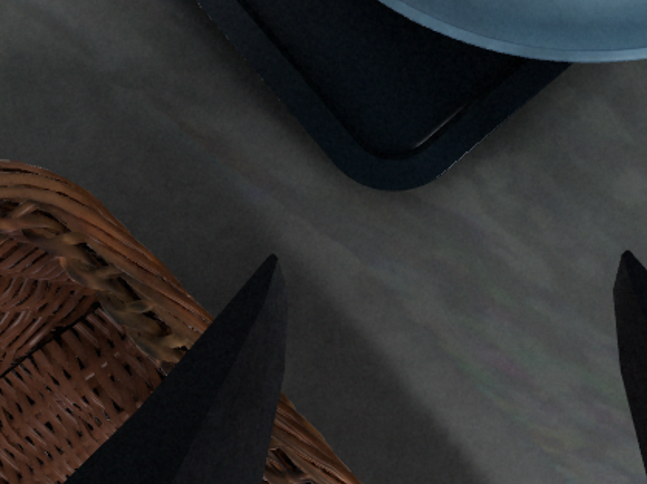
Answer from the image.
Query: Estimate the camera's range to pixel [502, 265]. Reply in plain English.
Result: From where the picture was taken, pixel [502, 265] is about 22.2 centimetres away.
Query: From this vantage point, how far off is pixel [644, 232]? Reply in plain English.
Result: Seen from the camera, pixel [644, 232] lies at a depth of 21.0 centimetres.
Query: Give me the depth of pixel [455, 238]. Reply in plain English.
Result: Pixel [455, 238] sits 22.3 centimetres from the camera.
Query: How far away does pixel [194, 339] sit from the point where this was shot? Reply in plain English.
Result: Looking through the camera, pixel [194, 339] is about 17.6 centimetres away.
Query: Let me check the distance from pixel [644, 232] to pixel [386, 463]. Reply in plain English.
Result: Pixel [386, 463] lies at a distance from pixel [644, 232] of about 11.7 centimetres.
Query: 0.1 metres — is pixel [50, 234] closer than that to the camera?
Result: No.
